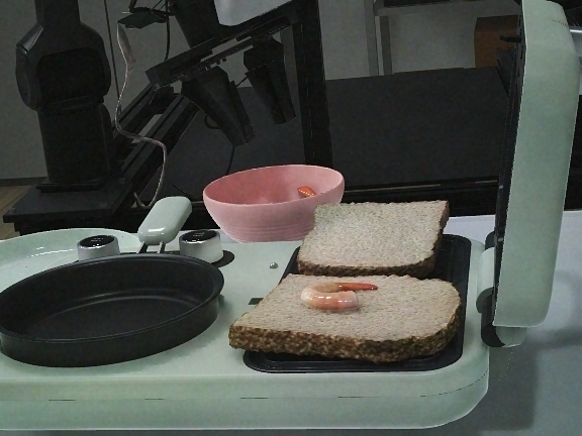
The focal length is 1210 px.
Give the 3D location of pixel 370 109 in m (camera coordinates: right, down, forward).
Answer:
(0.118, -0.162, 1.810)

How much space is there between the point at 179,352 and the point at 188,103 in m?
1.132

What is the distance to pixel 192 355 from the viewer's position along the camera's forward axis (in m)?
0.766

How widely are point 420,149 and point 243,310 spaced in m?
0.763

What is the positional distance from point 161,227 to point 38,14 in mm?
512

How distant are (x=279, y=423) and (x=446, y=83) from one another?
50.04 inches

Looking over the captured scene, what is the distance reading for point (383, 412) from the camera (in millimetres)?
721

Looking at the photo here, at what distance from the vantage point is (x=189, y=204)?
95.8 cm

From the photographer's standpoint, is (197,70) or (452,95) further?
(452,95)

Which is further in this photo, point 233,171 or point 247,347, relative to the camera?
point 233,171

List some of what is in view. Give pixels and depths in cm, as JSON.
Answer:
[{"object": "shrimp", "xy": [342, 299], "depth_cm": 76.3}, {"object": "black round frying pan", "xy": [91, 306], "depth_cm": 89.9}]

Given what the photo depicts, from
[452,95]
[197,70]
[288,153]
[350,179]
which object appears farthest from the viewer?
[452,95]

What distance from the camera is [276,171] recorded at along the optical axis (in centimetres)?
119.1

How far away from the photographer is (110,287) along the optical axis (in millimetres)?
910

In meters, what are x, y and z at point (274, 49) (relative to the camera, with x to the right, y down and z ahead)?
(-0.015, -0.148, 1.064)

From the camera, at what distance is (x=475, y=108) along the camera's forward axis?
174.8 centimetres

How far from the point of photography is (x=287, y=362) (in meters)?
0.740

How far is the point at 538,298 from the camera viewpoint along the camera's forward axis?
687 mm
